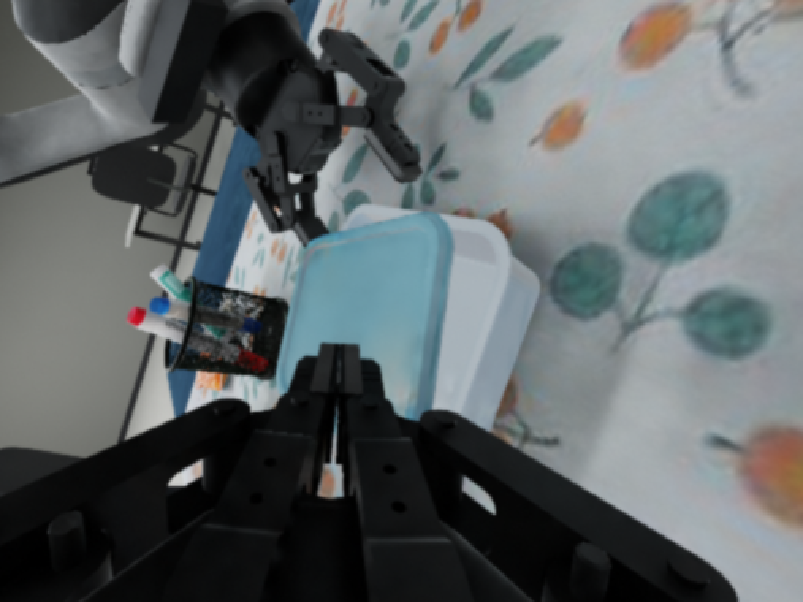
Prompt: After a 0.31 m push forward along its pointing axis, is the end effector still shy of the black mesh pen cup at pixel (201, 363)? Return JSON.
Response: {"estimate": false}

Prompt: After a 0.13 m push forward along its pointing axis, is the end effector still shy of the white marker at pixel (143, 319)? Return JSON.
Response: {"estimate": true}

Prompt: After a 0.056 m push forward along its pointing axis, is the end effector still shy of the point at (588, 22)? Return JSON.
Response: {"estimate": true}

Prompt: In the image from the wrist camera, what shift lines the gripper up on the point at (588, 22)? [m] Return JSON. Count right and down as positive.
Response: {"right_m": 0.119, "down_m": -0.141}

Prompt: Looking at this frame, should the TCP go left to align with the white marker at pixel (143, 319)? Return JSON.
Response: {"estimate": true}

